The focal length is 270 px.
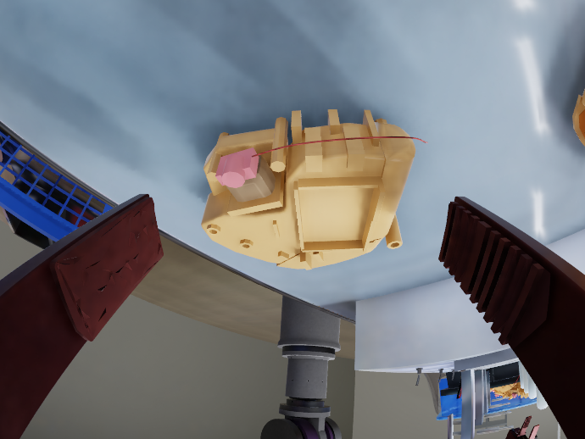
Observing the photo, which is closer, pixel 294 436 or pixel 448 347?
pixel 448 347

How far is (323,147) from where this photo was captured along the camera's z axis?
7.9cm

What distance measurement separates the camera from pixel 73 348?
4.1cm

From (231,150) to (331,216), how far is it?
43mm

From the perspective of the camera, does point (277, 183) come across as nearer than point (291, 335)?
Yes

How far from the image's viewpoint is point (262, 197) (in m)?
0.092

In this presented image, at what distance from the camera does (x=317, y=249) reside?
0.112 metres

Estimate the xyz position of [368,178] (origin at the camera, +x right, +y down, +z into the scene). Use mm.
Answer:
(23, -13, 81)

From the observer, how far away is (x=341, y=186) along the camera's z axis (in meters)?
0.080

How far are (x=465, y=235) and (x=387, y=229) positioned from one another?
1.70 inches

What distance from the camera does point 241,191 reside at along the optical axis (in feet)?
0.294

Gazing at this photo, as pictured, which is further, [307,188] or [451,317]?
[451,317]

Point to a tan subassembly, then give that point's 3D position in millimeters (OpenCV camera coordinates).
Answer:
(310,214), at (7, -2, 99)

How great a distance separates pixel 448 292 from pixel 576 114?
0.553 feet

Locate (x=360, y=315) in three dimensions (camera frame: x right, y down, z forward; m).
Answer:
(0.063, 0.090, 0.237)

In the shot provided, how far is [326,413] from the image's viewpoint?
51.5 cm

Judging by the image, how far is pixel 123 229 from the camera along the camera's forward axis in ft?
0.203

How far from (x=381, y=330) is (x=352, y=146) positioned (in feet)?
0.635
